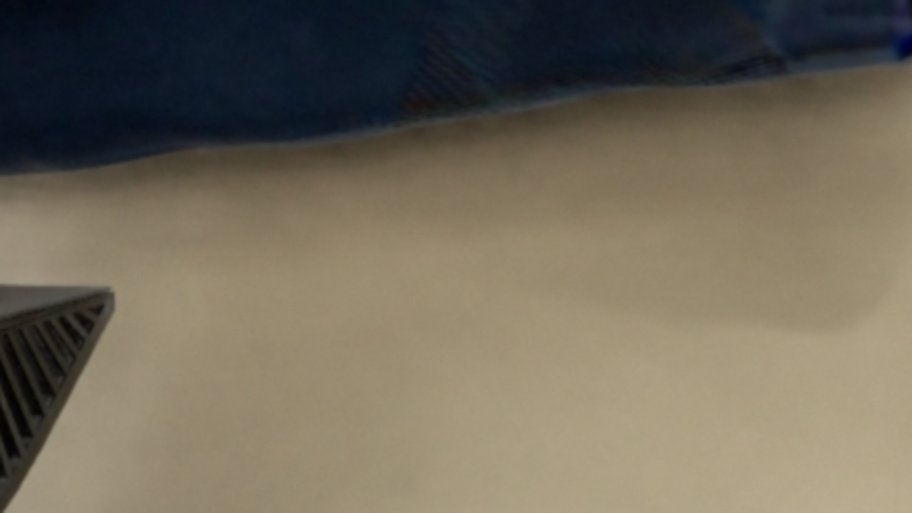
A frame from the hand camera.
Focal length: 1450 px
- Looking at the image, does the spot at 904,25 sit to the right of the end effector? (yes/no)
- Yes.
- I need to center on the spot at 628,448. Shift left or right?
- Right.
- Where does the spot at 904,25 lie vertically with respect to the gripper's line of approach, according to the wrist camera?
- Up: 18 mm.
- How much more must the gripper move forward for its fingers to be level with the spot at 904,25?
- 42 mm.
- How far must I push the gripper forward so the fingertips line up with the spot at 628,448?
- 57 mm.
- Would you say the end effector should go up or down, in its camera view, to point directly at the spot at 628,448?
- Down.
